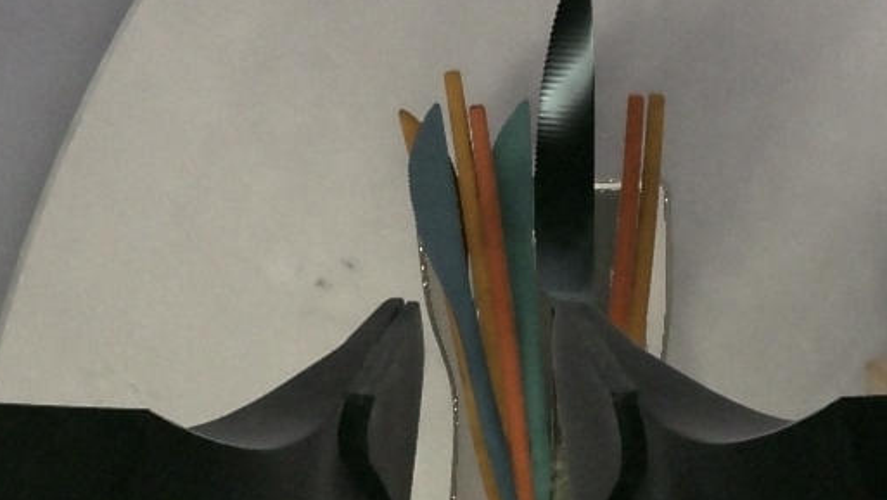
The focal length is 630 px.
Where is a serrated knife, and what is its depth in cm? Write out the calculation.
Position in the image: (567, 121)
Opposite edges: (538, 131), (594, 131)
Size in pixels = 594 − 538 = 56 px
Real size ≈ 1.6 cm
Distance = focal length × real size / size in pixels = 630 × 1.6 / 56 = 18.0 cm
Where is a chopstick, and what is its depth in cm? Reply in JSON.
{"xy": [652, 199], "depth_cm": 18.0}
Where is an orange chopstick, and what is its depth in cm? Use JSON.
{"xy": [635, 123], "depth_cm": 16.7}
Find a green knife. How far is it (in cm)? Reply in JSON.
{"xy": [521, 189], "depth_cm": 18.6}
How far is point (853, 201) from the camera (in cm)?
23.3
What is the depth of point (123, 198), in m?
0.282
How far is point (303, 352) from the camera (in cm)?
28.7
